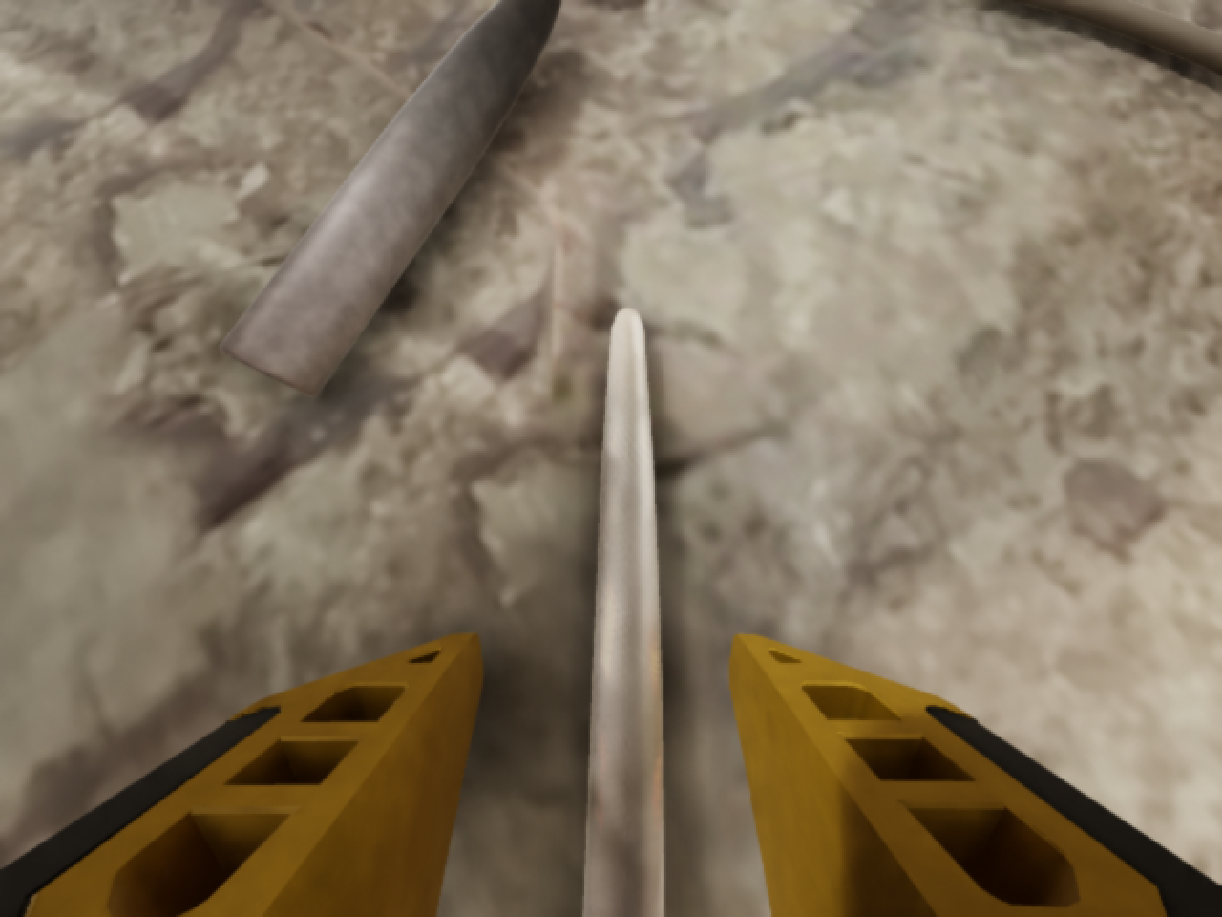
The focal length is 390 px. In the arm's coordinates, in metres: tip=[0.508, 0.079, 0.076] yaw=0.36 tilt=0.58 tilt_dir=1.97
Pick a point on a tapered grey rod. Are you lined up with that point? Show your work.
Tapered grey rod: pixel (380, 197)
Where the gripper would land: (608, 635)
Error right in the picture ~ -0.061 m
Error up in the picture ~ 0.111 m
Picture right, in the arm's axes = (cos(yaw), sin(yaw)) = (cos(0.36), sin(0.36)) = (0.936, 0.352)
Picture up, in the arm's axes = (-sin(yaw), cos(yaw)) = (-0.352, 0.936)
Move = error right * picture right + error up * picture up = -0.061 * (0.936, 0.352) + 0.111 * (-0.352, 0.936) = (-0.096, 0.082) m
New position = tip + move = (0.508, 0.079) + (-0.096, 0.082) = (0.412, 0.161) m
Length of the move = sqrt((-0.096)**2 + 0.082**2) = 0.126 m
Lined up (within 0.02 m)? 0.126 >= 0.02, so no
